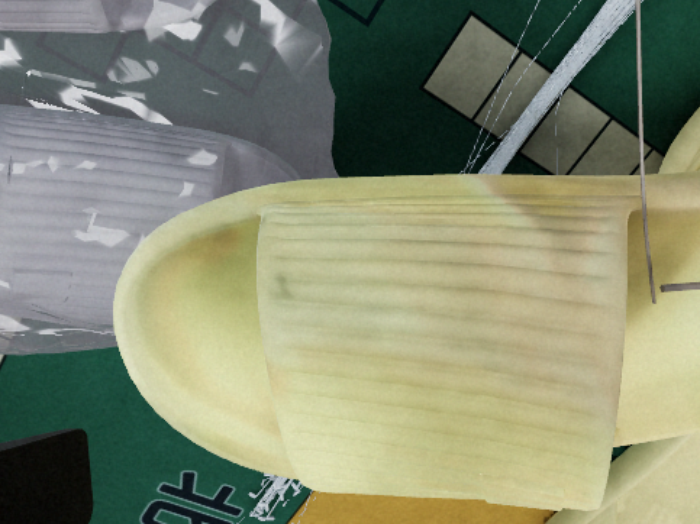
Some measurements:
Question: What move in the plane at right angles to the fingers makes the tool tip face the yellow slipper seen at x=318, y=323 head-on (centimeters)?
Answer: 2.1 left; 0.9 up

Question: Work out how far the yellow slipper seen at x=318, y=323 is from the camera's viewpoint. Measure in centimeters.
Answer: 12.0

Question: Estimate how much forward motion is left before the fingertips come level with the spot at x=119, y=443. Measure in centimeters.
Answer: 23.4

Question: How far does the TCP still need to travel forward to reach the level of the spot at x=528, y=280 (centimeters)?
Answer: 3.1

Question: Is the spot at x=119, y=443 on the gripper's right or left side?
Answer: left

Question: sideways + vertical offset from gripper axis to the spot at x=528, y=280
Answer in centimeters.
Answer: 2.3 right; 2.1 up

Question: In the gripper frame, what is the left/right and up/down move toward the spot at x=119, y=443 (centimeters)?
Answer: 17.2 left; 13.9 down

